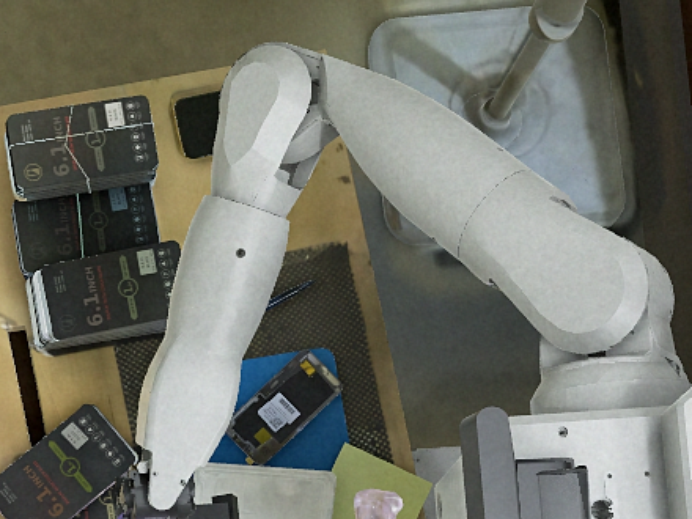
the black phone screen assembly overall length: 0.5 ft.
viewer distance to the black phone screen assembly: 9.1 ft.
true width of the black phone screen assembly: 0.2 ft.
